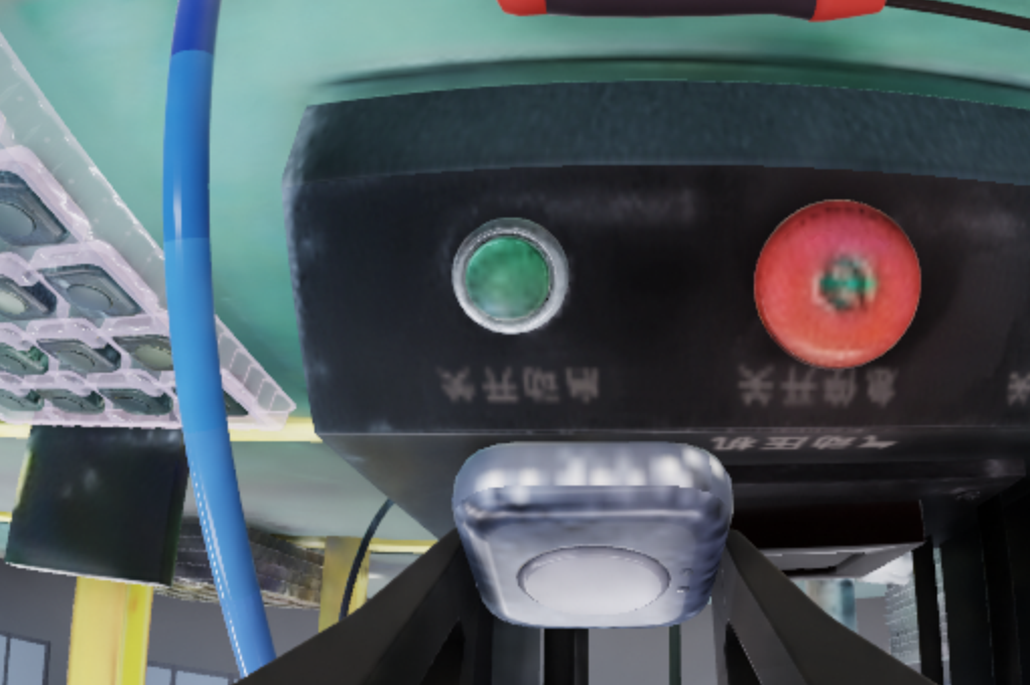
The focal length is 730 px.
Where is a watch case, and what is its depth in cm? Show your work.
Position in the image: (654, 567)
Edge pixels: (459, 534), (727, 534)
Apparent size = 727 - 459 = 268 px
True size ~ 3.7 cm
Depth = focal length * true size / apparent size = 730 * 3.7 / 268 = 10.1 cm
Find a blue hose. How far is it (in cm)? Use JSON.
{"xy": [186, 303], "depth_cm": 11.7}
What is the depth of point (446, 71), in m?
0.180
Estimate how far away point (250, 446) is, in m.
0.508
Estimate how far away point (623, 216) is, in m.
0.170
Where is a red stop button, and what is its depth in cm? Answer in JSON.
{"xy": [831, 266], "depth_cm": 15.6}
